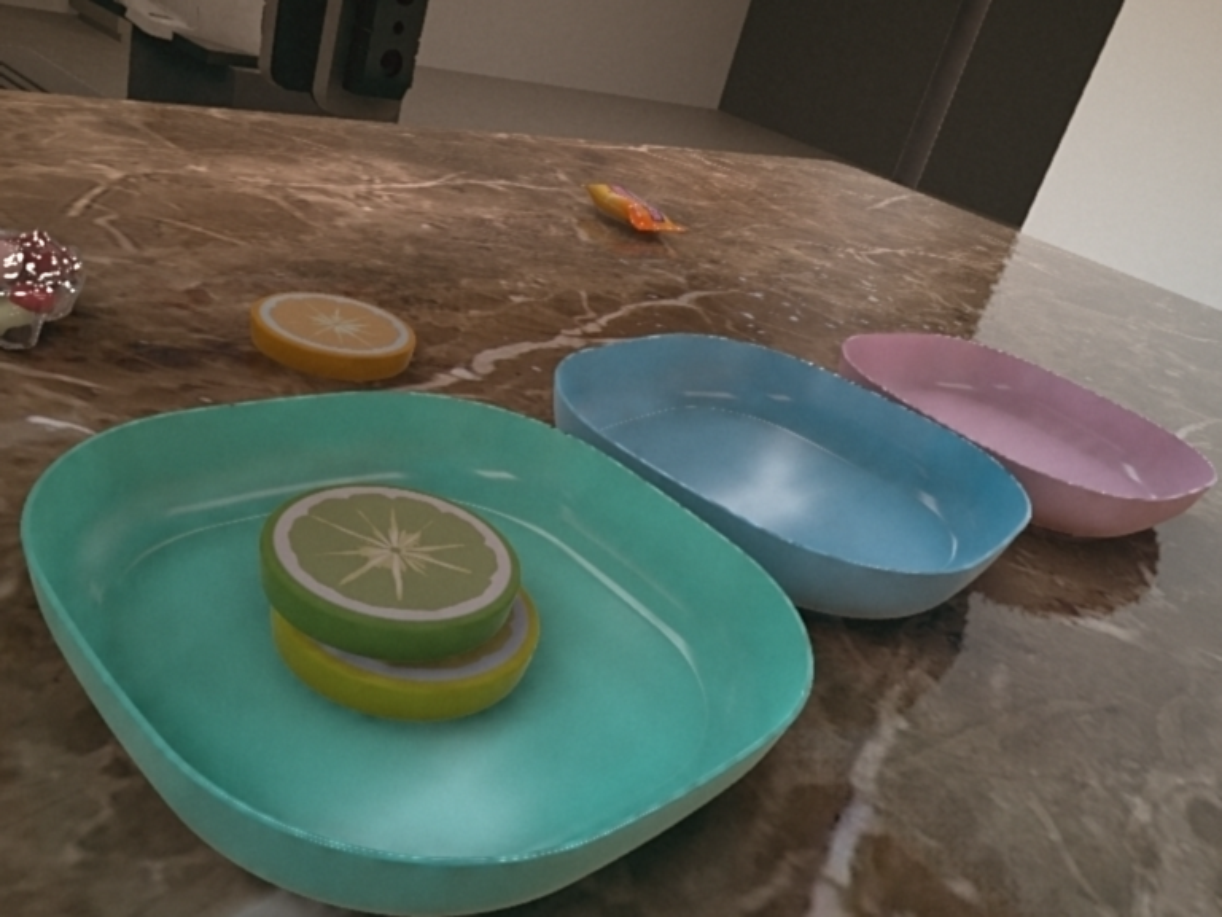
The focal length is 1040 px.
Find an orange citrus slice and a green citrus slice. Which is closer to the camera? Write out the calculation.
Orange citrus slice: at (320, 336), depth ≈ 31.3 cm
Green citrus slice: at (439, 585), depth ≈ 19.5 cm
Depths: 19.5 < 31.3
Closer: green citrus slice
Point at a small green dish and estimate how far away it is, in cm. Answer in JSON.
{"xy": [217, 728], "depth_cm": 17.3}
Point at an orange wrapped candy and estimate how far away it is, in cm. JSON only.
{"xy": [605, 198], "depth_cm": 58.5}
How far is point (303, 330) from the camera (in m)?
0.314
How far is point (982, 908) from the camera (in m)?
0.189
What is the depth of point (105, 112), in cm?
49.9
